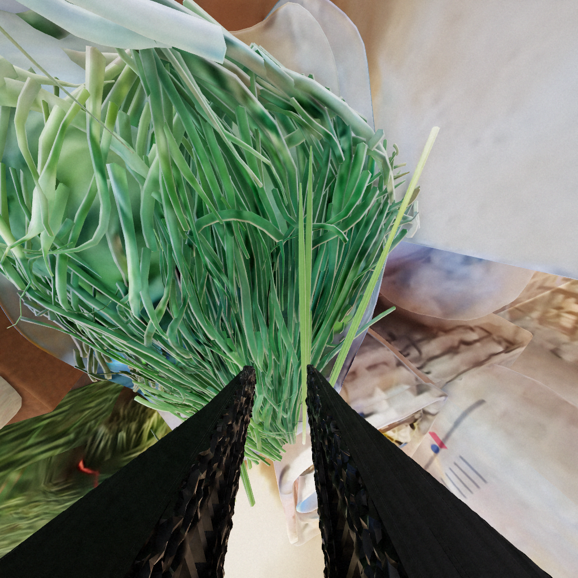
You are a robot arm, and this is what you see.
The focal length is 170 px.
<question>Do you think pixel (35, 67) or the light-green stalk at (362, 307) is closer to the camera?</question>
<answer>pixel (35, 67)</answer>
<question>How far does the camera sit from pixel (422, 501) (cm)? Leave out the unit.</question>
<answer>3</answer>
<question>is pixel (393, 438) nearer to camera compared to pixel (208, 360)</question>
<answer>No</answer>
<question>Checking: how far is pixel (251, 236) from my camera right now (cm)? Leave out the unit.</question>
<answer>14</answer>
<question>Estimate depth: pixel (248, 170). In cm, please. Leave out the unit.</question>
<answer>9</answer>
<question>distance from camera to pixel (98, 230) (cm)? Leave out the unit.</question>
<answer>9</answer>
